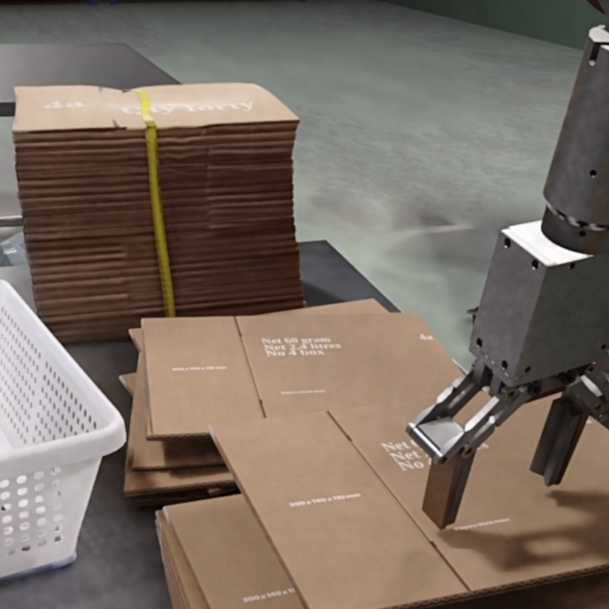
The surface at (257,143) is it farther from camera than the white plastic basket located at (76,464)?

yes

Work out which of the surface at (323,254) and the surface at (354,358) is closer to the camera.

surface at (354,358)

Checking: how far is the surface at (12,465) from my camera right now in mm? Just the number.

727

